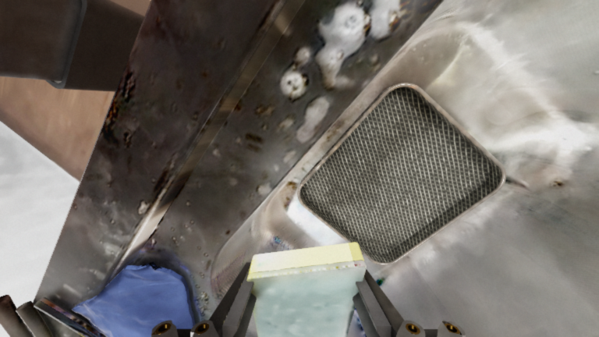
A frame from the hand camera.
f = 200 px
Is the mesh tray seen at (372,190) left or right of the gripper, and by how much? right 124 millimeters
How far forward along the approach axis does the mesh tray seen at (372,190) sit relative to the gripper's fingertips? about 174 millimeters
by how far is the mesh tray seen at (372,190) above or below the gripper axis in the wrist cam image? up 41 millimeters
